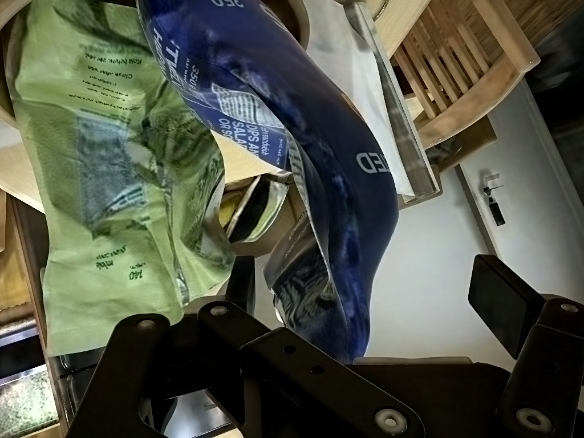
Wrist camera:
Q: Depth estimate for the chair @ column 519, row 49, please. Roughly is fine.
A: 76 cm
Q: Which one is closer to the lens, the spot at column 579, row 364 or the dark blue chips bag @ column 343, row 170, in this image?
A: the spot at column 579, row 364
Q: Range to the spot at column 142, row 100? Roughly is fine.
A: 38 cm
